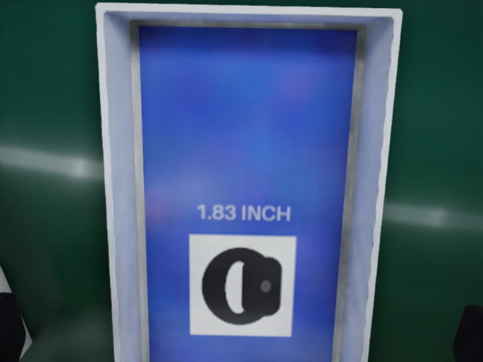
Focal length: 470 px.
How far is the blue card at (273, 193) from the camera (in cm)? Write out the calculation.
Physical size ≈ 6.0 cm
Edges: (144, 193), (344, 193)
Size in the image = 344 − 144 = 200 px
Distance from the camera = focal length × physical size ÷ size in the image = 470 × 6.0 ÷ 200 = 14.1 cm
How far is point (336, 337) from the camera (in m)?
0.156
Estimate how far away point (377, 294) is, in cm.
15.4
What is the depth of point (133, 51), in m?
0.133
